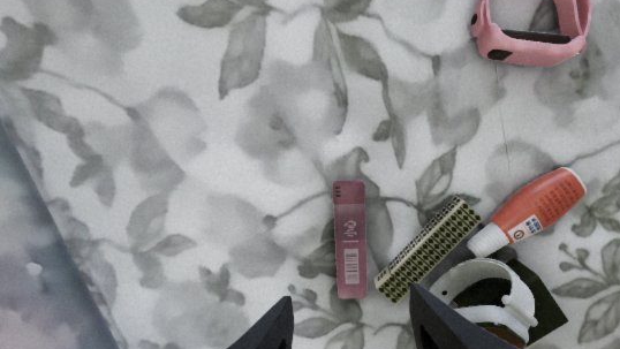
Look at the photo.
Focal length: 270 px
> The red glue bottle at (x=553, y=186) and the patterned rectangular block at (x=463, y=218), which one is more close to the robot fingers?
The patterned rectangular block.
> Please report the distance between the fingertips and the pink rectangular bar at (x=354, y=244).
2.6 in.
> Please say whether the surface at (x=7, y=320) lies to the right of the robot's hand. Reply YES or NO.
NO.
> Horizontally speaking, is the surface at (x=115, y=341) right of the tool tip? Reply YES or NO.
NO.
> What's the remaining forward stroke to the surface at (x=7, y=320)?
1.4 in.
